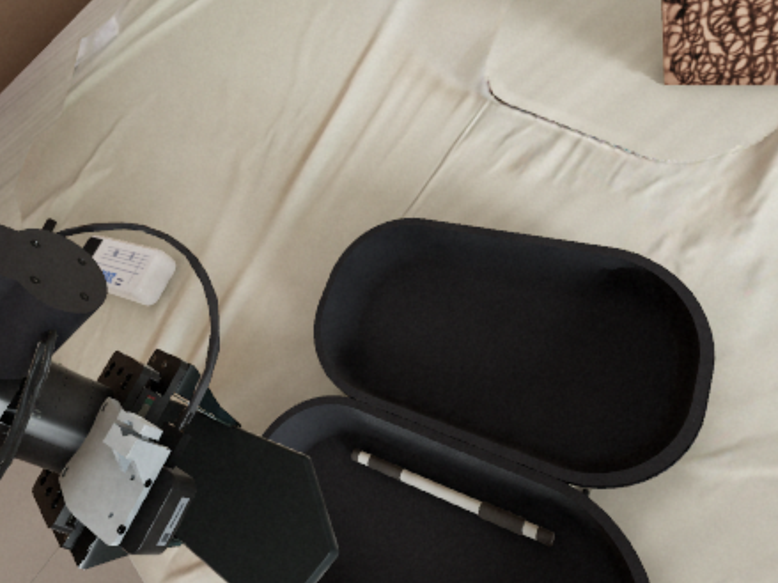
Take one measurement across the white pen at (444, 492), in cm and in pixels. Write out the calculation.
True span ≈ 15.9 cm
Edge pixels: (352, 451), (553, 540)
Span in pixels = √((553 - 352)² + (540 - 451)²) = 220 px
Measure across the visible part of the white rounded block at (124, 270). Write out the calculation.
True span ≈ 7.2 cm
Edge pixels: (116, 295), (134, 242)
Span in pixels = √((134 - 116)² + (295 - 242)²) = 56 px
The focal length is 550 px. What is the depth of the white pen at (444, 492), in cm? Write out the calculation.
Distance = focal length × true span / span in pixels = 550 × 15.9 / 220 = 39.8 cm
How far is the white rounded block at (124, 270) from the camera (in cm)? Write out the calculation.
Distance = focal length × true span / span in pixels = 550 × 7.2 / 56 = 70.7 cm
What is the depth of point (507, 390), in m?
0.44
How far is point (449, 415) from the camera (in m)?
0.45
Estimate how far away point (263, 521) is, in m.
0.36
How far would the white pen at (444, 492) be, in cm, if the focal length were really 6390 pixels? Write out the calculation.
Distance = focal length × true span / span in pixels = 6390 × 15.9 / 220 = 461.8 cm
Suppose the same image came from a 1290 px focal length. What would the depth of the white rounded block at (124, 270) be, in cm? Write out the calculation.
Distance = focal length × true span / span in pixels = 1290 × 7.2 / 56 = 165.9 cm
